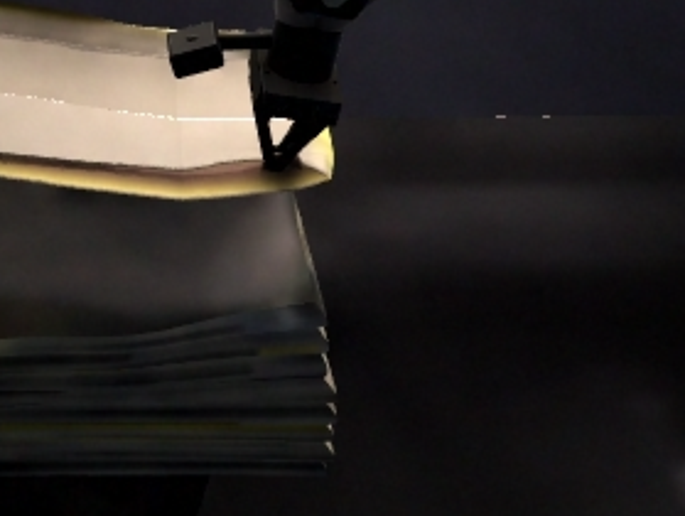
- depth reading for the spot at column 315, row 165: 223 cm
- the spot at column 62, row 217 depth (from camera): 230 cm
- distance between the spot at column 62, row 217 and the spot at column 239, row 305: 17 cm
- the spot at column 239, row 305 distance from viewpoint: 228 cm
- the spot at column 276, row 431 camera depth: 240 cm
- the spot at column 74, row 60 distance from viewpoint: 241 cm
